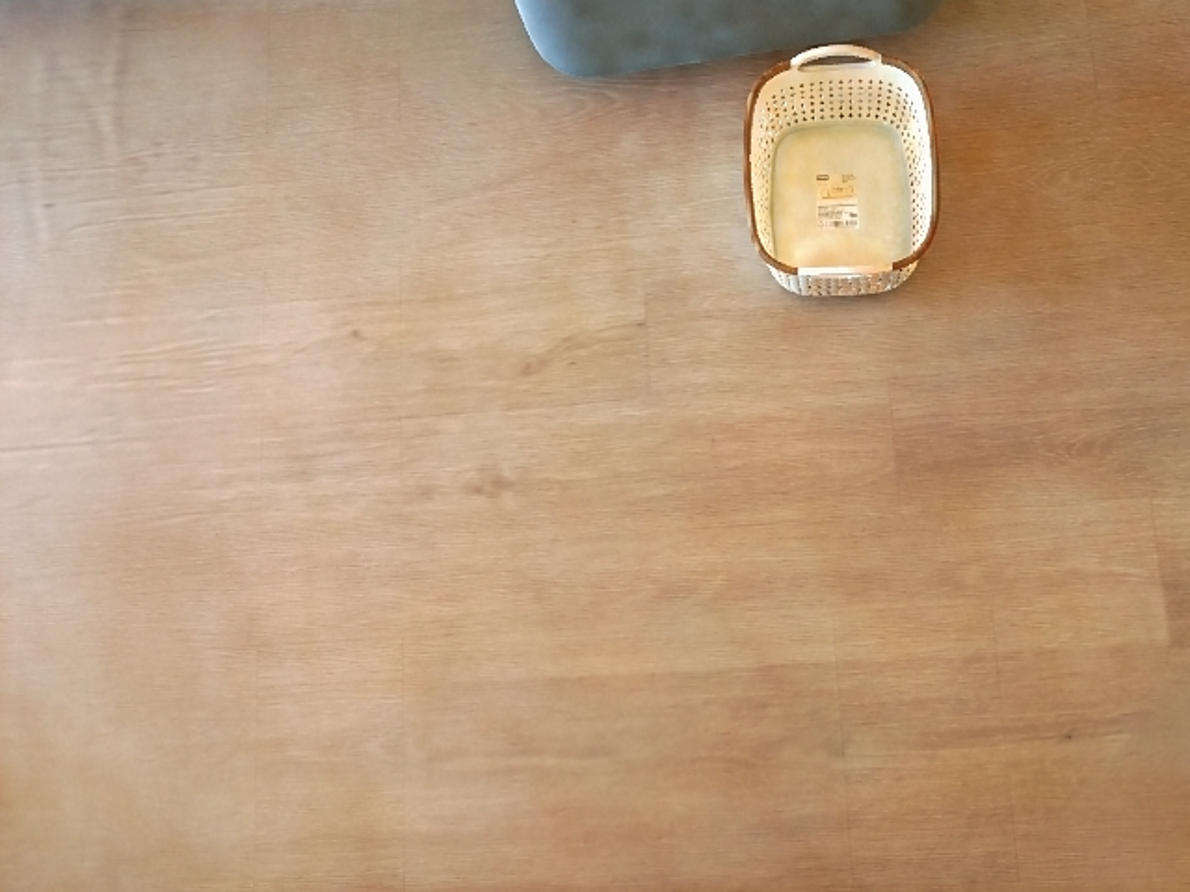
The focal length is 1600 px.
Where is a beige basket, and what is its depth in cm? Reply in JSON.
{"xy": [846, 177], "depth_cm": 213.0}
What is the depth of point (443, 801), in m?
2.013
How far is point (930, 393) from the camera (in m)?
2.054
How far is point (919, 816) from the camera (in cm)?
192.8
